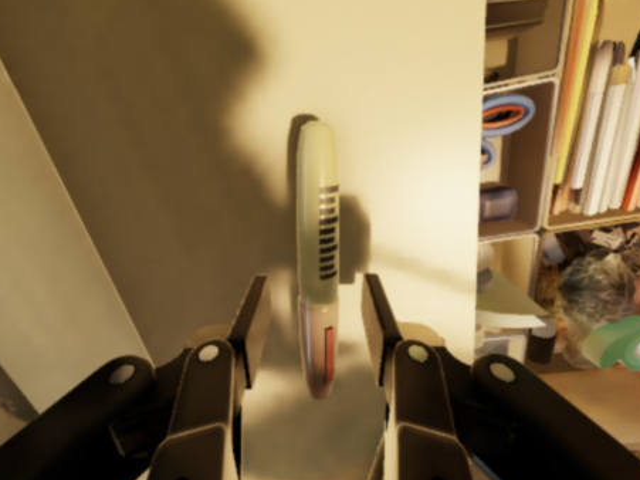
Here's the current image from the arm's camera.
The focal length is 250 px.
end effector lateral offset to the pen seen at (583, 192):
Right by 28.5 cm.
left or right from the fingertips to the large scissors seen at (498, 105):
Right.
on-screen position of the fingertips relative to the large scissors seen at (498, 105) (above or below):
Below.
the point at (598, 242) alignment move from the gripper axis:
Right by 32.3 cm, down by 5.3 cm.
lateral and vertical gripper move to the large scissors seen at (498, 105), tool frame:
Right by 18.1 cm, up by 9.0 cm.
